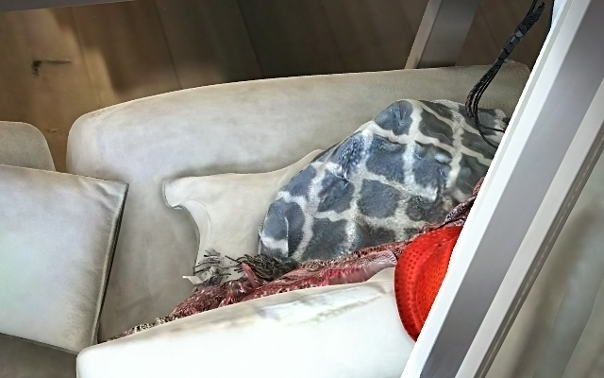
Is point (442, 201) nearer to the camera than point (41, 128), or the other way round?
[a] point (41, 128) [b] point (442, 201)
[b] point (442, 201)
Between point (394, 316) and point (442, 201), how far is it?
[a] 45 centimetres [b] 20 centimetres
[a] 45 centimetres
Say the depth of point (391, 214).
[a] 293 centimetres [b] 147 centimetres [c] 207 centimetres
[a] 293 centimetres
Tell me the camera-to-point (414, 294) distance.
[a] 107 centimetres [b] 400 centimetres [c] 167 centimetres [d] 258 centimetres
[d] 258 centimetres
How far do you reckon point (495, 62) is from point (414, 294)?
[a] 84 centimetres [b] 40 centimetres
[b] 40 centimetres
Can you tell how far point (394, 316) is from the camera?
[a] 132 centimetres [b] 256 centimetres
[b] 256 centimetres
